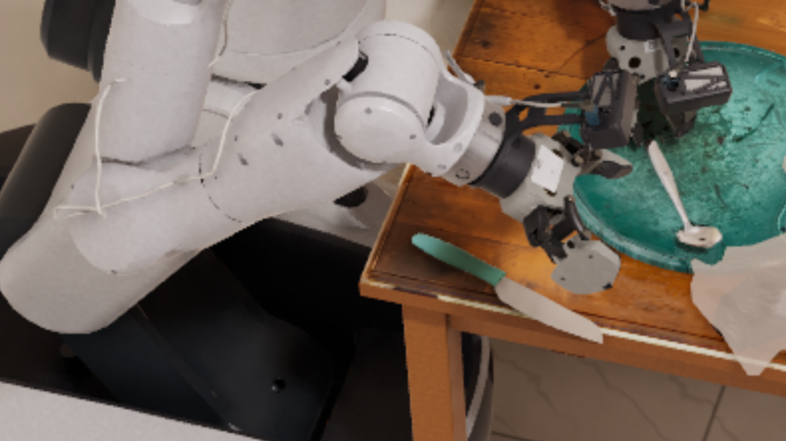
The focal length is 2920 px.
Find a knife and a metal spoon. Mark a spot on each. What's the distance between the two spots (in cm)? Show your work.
Knife: at (432, 247), depth ≈ 280.6 cm
Metal spoon: at (663, 171), depth ≈ 287.0 cm
Offset across the image ≈ 23.6 cm
Depth offset = 287.0 - 280.6 = 6.4 cm
Distance = √(offset across the image² + depth offset²) = √(23.6² + 6.4²) = 24.5 cm
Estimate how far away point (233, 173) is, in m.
2.463
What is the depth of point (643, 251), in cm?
280.0
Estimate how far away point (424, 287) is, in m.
2.791
